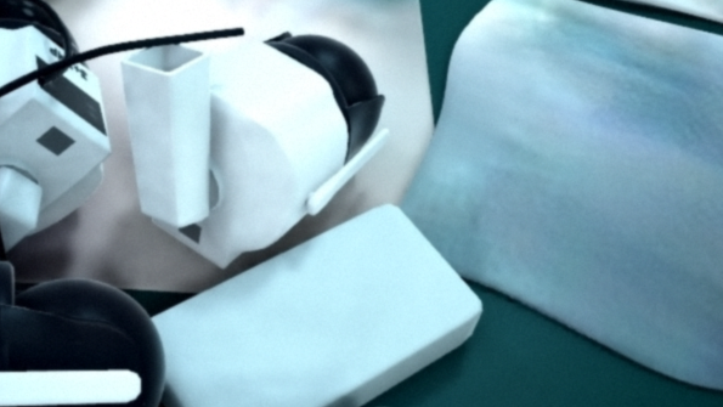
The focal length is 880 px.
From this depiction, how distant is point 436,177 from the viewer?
25.53 inches

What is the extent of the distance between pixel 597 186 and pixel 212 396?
33.9 cm

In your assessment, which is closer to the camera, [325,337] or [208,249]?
[325,337]

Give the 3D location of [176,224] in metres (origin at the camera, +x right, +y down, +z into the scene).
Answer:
(-0.104, 0.012, 0.496)

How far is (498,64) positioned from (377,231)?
245 millimetres

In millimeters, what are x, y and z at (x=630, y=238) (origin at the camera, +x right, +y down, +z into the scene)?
(192, 25, 636)

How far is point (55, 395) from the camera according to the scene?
397mm

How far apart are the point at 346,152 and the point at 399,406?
162 millimetres

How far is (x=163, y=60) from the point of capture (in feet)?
1.589

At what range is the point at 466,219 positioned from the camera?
62.5 cm

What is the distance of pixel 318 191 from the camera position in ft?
1.746

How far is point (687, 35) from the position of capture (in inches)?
31.74

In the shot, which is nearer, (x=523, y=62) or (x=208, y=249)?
(x=208, y=249)

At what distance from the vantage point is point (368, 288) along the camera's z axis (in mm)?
537

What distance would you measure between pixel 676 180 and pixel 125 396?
0.456 meters

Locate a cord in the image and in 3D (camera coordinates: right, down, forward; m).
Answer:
(174,38), at (-0.102, -0.090, 0.474)

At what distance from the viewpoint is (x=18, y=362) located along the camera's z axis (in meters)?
0.400

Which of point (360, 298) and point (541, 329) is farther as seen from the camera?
point (541, 329)
